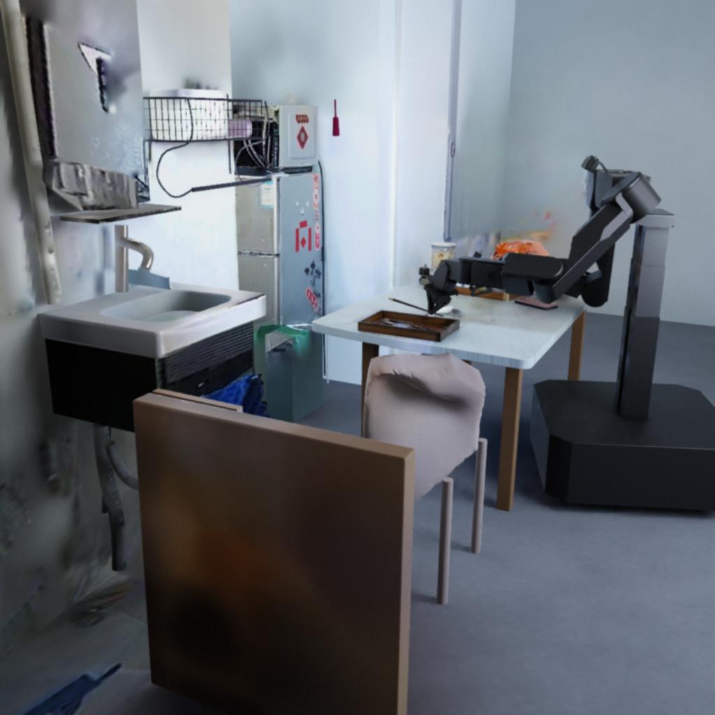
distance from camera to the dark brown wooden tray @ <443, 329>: 2.6 m.
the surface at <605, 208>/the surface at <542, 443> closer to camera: The surface at <605, 208>.
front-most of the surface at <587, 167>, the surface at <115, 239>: The surface at <115, 239>.
